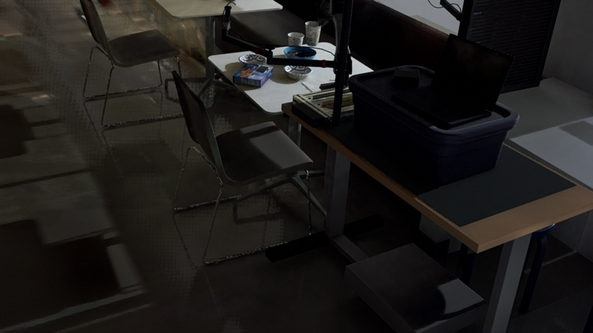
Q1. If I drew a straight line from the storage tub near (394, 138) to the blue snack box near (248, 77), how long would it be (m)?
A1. 1.0 m

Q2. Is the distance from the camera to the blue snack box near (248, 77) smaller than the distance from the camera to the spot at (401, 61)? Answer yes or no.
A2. yes

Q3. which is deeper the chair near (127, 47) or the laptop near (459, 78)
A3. the chair

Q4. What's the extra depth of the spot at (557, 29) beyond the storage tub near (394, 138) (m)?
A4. 0.8 m

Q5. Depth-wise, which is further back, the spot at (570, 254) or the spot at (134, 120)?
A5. the spot at (134, 120)

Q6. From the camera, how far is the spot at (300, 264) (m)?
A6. 3.3 m

